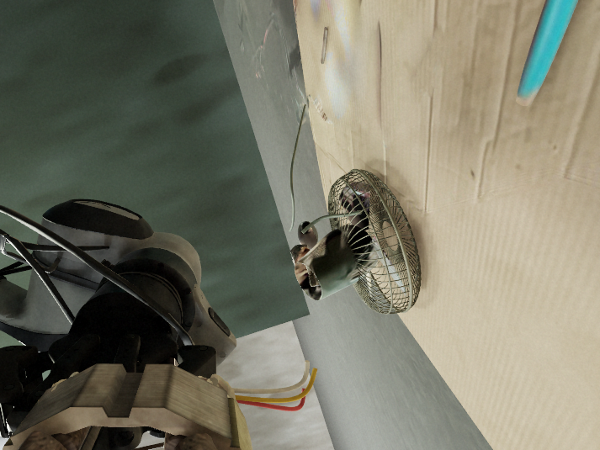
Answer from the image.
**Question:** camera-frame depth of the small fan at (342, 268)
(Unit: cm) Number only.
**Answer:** 55.4

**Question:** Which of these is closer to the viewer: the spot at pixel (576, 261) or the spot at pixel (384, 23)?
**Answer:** spot at pixel (576, 261)

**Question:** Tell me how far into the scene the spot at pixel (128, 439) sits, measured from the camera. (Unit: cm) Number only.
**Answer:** 14.9

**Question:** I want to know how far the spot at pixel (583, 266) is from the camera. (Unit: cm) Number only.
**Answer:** 30.1

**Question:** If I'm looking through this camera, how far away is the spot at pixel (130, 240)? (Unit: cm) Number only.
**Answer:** 34.9

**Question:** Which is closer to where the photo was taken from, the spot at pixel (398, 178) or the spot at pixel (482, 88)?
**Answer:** spot at pixel (482, 88)

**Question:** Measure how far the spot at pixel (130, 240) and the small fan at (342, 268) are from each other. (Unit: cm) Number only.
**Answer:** 30.6

